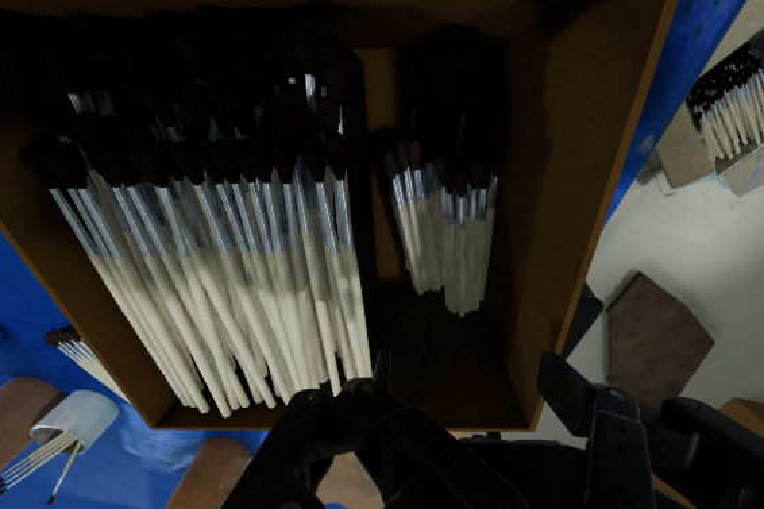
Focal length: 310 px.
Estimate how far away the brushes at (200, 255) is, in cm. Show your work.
True size ≈ 21.1 cm
Endpoints: (185, 28), (209, 389)
Size in pixels = sqrt((209 - 185)^2 + (389 - 28)^2) = 362 px
Depth = focal length * true size / size in pixels = 310 * 21.1 / 362 = 18.1 cm
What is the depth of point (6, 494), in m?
0.769
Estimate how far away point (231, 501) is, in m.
0.066
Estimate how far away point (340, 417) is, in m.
0.104
